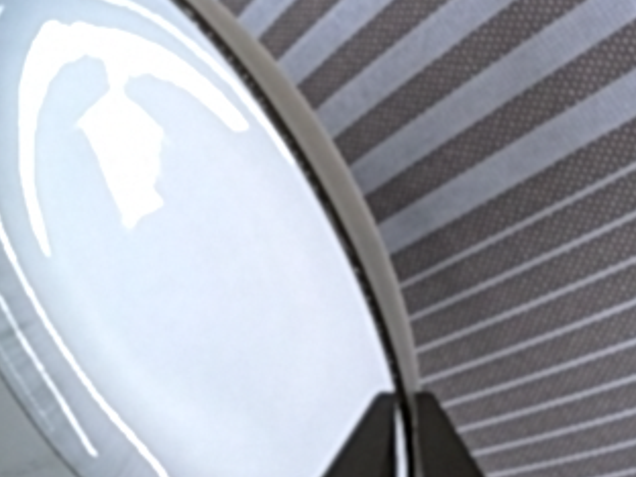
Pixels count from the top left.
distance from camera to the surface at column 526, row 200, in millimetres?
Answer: around 201 mm
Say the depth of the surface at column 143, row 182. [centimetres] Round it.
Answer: around 16 cm
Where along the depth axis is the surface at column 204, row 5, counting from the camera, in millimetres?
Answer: around 99 mm
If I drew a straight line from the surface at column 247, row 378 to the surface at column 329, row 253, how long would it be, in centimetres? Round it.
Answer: around 5 cm
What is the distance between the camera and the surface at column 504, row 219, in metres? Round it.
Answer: around 0.21 m
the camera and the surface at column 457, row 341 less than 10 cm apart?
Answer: no
